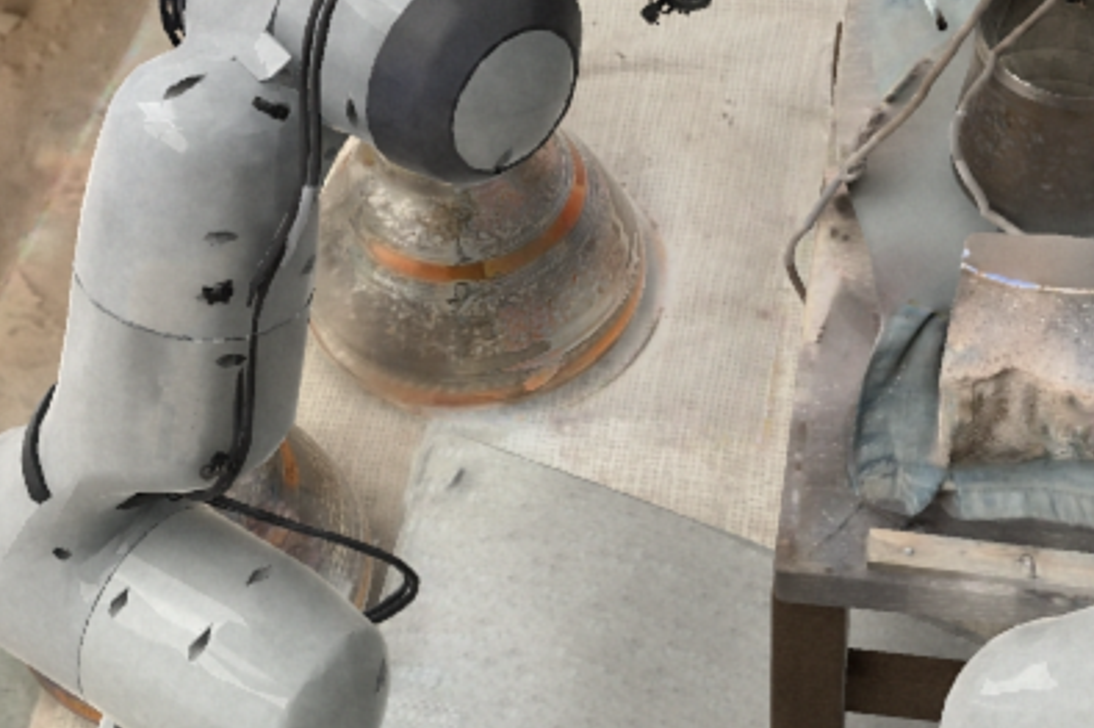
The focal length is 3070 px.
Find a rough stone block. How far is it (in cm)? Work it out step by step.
Pixel: (1028, 383)
Endpoints: (1049, 456), (1058, 235)
Span in pixels = sqrt((1058 - 1049)**2 + (456 - 235)**2) = 221 px
Actual span ~ 12.7 cm
Depth = focal length * actual span / span in pixels = 3070 * 12.7 / 221 = 176.4 cm
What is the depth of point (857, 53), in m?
2.031
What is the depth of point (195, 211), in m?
1.319
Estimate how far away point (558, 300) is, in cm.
217.0
